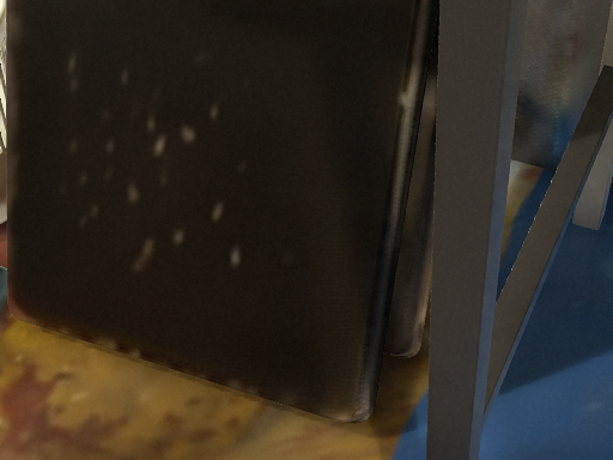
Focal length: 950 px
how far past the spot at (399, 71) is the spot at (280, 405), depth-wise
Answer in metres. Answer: 0.170 meters
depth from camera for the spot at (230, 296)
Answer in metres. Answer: 0.892 meters
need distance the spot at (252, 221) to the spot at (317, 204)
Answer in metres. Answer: 0.068 meters
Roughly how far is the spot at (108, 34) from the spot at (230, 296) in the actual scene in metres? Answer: 0.265 meters
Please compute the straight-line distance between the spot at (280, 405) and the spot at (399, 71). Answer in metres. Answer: 0.360 meters
